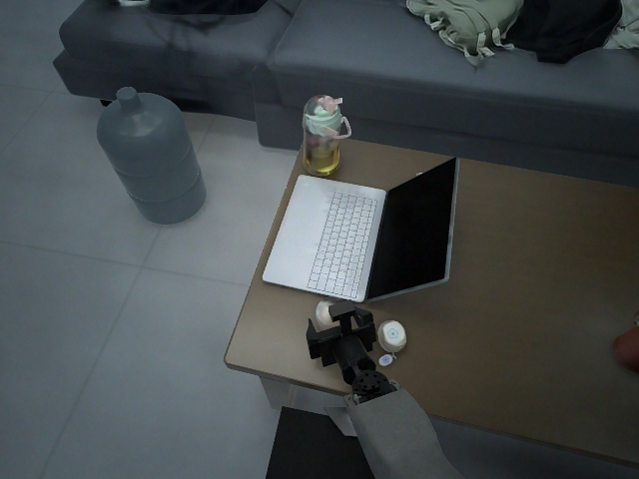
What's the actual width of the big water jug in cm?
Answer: 26.8 centimetres
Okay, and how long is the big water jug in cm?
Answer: 49.5 centimetres
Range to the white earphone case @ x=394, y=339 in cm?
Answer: 88.2 centimetres
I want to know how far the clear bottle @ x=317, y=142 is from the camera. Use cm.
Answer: 106.7 centimetres
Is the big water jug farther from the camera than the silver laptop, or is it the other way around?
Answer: the big water jug
